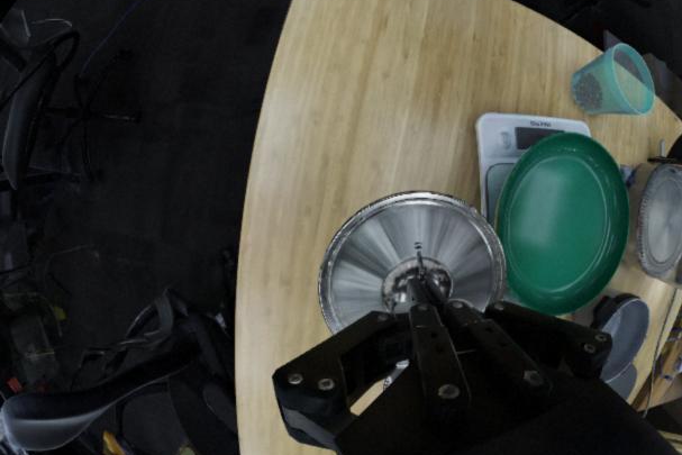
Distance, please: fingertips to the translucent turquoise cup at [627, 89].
Approx. 337 mm.

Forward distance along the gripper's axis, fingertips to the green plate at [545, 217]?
Approx. 92 mm.

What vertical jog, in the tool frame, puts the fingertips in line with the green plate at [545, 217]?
Up 35 mm.

